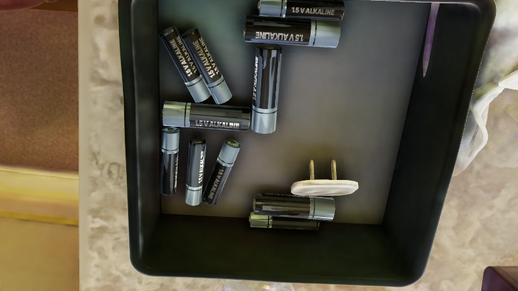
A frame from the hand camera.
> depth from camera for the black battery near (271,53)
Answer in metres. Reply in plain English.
The black battery near (271,53) lies at roughly 0.261 metres from the camera.
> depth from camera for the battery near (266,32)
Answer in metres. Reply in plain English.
The battery near (266,32) lies at roughly 0.256 metres from the camera.
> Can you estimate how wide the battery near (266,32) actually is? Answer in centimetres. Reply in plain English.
The physical width of the battery near (266,32) comes out to 1.4 centimetres.
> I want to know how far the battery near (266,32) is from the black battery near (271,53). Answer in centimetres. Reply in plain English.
In the real scene, the battery near (266,32) and the black battery near (271,53) are separated by 1.2 centimetres, point to point.
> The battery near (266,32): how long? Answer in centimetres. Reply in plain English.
Taking its longest dimension, the battery near (266,32) measures about 5.0 centimetres.
